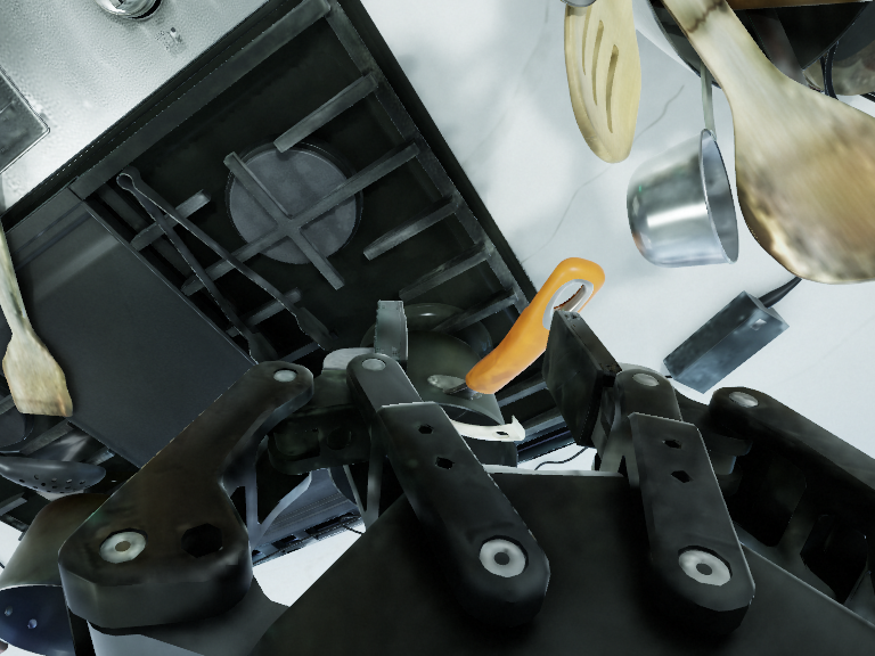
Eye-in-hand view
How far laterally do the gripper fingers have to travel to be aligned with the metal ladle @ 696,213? Right by 11.7 centimeters
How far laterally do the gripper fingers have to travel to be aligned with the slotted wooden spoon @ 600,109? Right by 5.3 centimeters
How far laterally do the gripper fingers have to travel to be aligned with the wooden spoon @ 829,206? Right by 16.2 centimeters
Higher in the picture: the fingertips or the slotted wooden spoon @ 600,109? The slotted wooden spoon @ 600,109
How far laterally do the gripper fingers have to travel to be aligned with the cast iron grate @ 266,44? Left by 10.6 centimeters
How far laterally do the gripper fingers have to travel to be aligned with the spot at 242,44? Left by 12.9 centimeters
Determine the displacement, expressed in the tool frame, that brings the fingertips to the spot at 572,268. Right by 8.6 centimeters / down by 3.8 centimeters / forward by 16.9 centimeters
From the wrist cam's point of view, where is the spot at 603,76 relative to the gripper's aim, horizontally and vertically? Right by 5.8 centimeters / up by 6.7 centimeters
